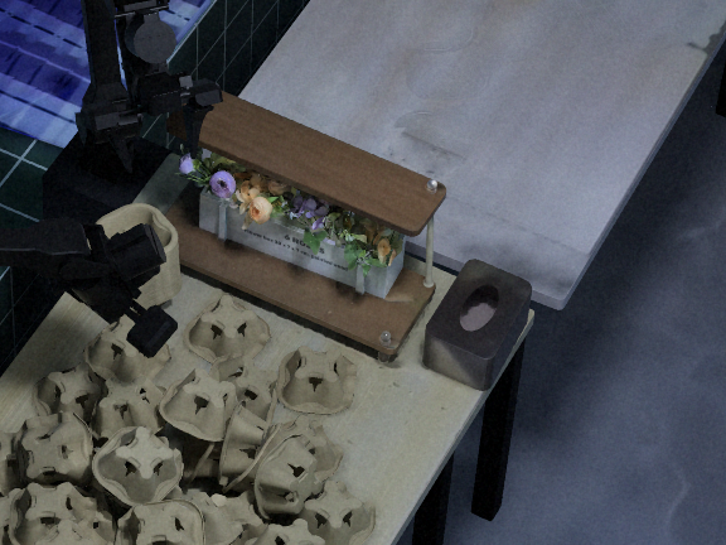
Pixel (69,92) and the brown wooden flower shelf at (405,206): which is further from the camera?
pixel (69,92)
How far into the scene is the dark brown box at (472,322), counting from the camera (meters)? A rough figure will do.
4.6 metres
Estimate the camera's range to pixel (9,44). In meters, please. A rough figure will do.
5.3 metres
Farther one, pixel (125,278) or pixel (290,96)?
pixel (290,96)
